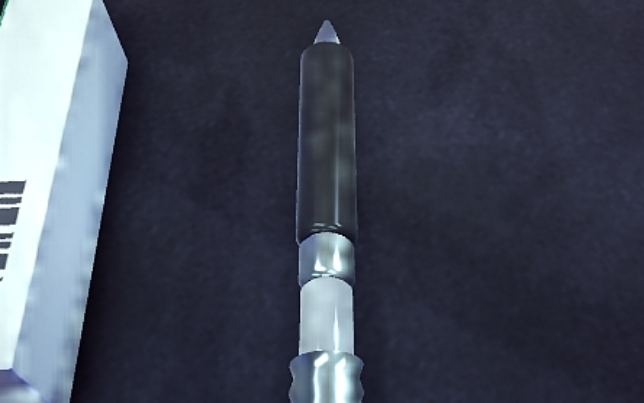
Depth of the spot at pixel (89,371) from the viewer?

16.4 cm

camera to the black pen at (316,393) distance pls

11.0 cm

Camera-to-spot at pixel (177,206) range?

18.3 cm

The spot at pixel (270,55) is further than the spot at pixel (308,71) by how much?

5.9 cm

Taking depth into account, what's the distance between the spot at pixel (65,165) and the black pen at (316,393)?

7.9 cm

distance from camera to the spot at pixel (540,199)?

17.7 cm

The spot at pixel (65,165): more than 30 cm from the lens or not?

No

